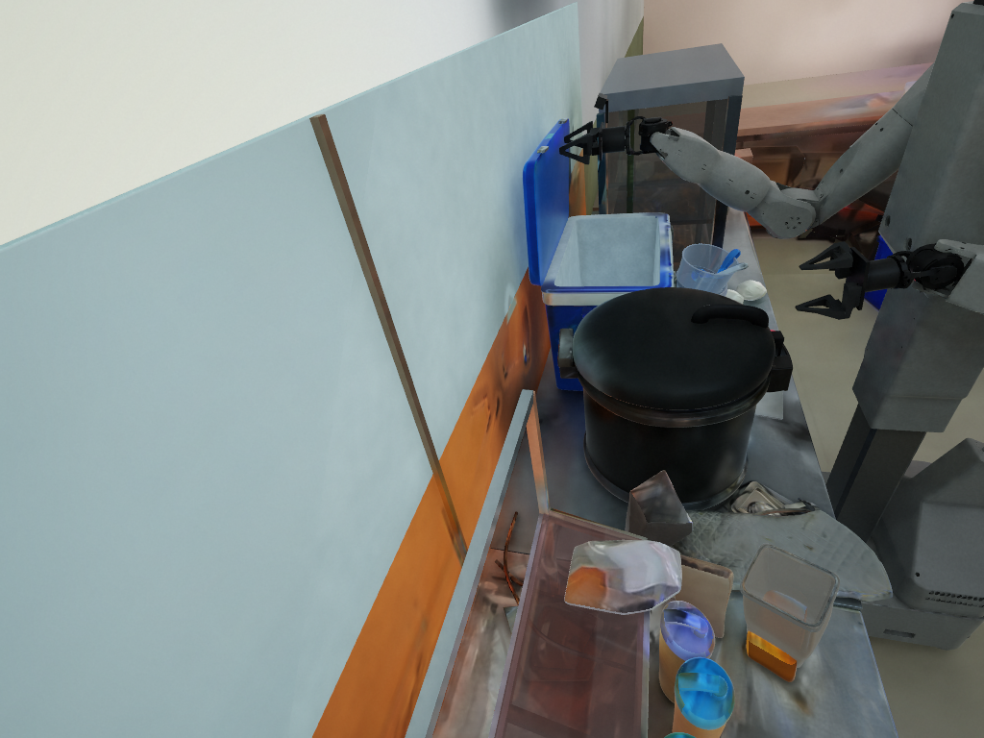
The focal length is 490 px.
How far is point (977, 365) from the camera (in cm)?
106.8
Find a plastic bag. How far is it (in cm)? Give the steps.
Position in the image: (624, 582)
Endpoints: (568, 577), (682, 577)
Size in pixels = 682 - 568 = 114 px
Actual size ≈ 17.1 cm
Distance from the camera = focal length × actual size / size in pixels = 490 × 17.1 / 114 = 73.5 cm
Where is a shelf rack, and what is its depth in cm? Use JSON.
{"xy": [576, 651], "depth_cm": 65.7}
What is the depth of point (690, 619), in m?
0.672
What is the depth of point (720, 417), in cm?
88.2
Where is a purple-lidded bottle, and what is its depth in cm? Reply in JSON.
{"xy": [695, 641], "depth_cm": 67.0}
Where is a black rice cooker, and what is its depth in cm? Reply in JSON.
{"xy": [636, 379], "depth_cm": 89.3}
